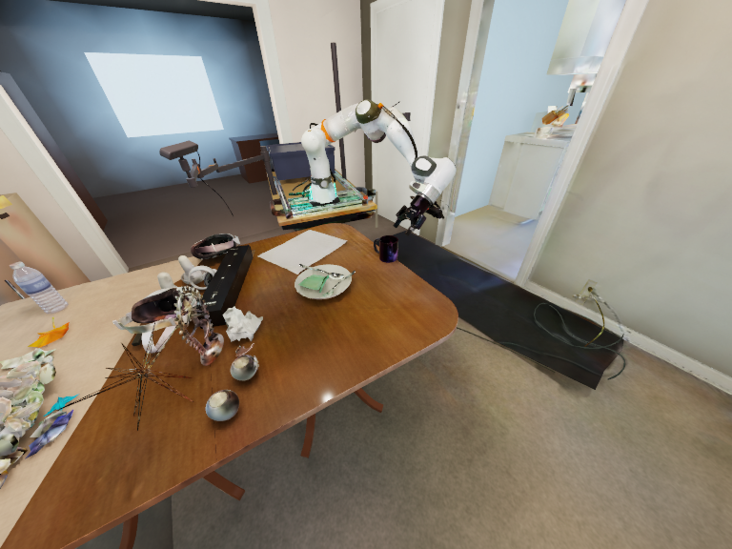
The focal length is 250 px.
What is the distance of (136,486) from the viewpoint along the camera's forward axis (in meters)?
0.49

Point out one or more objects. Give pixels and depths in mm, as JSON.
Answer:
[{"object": "white table mat", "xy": [311, 244], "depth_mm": 1279}, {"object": "openwork ornament", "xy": [207, 358], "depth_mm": 703}, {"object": "black mug", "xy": [389, 245], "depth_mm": 1060}, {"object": "blue pointed decoration", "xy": [40, 441], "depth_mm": 545}, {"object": "water bottle", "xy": [40, 292], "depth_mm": 867}]

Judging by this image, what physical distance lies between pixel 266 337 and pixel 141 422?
0.33 metres

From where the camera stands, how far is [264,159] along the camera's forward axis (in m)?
1.67

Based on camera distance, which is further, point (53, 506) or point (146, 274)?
point (146, 274)

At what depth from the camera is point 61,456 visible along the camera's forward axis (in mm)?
535

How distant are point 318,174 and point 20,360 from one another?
1299 mm

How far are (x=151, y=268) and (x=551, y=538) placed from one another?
1994 mm

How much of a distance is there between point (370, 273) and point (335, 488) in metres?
0.96

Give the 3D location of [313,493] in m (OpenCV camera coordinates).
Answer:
(-0.231, 0.953, 1.096)

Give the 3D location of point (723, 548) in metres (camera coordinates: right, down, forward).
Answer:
(1.329, 1.018, 0.934)

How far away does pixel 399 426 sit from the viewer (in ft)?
4.28

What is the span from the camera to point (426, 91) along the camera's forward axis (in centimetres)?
229.7

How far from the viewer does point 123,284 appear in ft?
3.44

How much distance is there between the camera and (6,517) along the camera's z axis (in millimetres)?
456

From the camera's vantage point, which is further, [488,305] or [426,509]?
[488,305]

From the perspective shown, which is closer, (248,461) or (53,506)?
(53,506)

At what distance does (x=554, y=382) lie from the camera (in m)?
1.48
